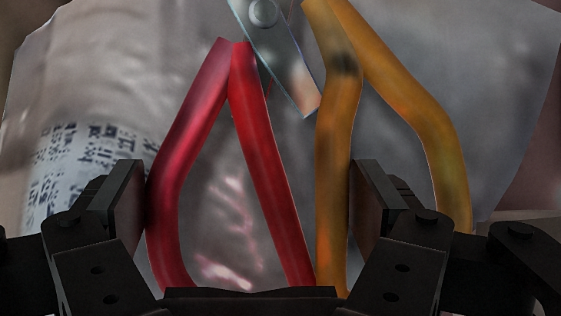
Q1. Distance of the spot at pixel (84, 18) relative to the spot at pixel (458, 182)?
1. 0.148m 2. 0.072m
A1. 1. 0.148m

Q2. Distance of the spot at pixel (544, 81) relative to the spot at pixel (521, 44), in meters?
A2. 0.015m

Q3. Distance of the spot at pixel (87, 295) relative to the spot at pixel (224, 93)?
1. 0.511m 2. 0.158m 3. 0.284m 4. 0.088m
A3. 4. 0.088m

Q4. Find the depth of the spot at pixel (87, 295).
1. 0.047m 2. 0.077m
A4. 2. 0.077m

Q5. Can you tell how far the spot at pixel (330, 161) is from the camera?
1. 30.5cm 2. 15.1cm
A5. 2. 15.1cm

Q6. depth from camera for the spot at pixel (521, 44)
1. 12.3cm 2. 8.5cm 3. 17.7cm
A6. 3. 17.7cm

